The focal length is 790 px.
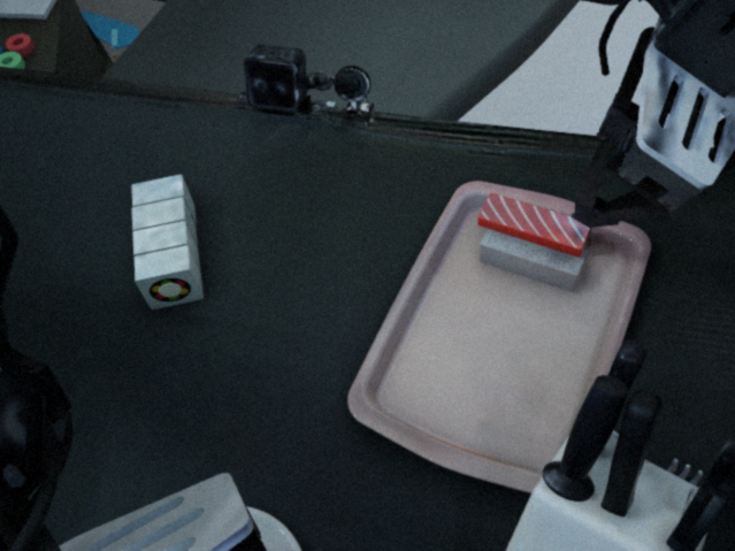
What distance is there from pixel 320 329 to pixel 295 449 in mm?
89

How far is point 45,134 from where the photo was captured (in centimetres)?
69.3

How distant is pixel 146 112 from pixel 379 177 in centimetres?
22.2

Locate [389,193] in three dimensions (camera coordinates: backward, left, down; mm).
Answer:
(-621, -17, -64)

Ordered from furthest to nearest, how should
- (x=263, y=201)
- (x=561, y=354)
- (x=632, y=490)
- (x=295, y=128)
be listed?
(x=295, y=128) → (x=263, y=201) → (x=561, y=354) → (x=632, y=490)

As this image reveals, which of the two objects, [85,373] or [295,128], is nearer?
[85,373]

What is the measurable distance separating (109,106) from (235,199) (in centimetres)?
16.9

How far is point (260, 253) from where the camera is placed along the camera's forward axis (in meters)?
0.60

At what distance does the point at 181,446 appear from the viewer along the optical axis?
1.688 ft

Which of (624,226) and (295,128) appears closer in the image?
(624,226)

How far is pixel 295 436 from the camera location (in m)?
0.51

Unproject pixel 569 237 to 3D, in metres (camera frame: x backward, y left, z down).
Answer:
(-0.539, -0.139, -0.026)

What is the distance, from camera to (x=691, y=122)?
0.41 meters

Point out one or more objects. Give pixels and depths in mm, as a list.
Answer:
- sharpening steel (592, 439): 326 mm
- knife (733, 452): 301 mm
- white block (146, 197): 590 mm

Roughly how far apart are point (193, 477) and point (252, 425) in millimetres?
48

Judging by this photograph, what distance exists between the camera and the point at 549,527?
34.0 cm

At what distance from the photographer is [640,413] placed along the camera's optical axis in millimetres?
316

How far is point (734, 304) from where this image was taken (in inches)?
21.17
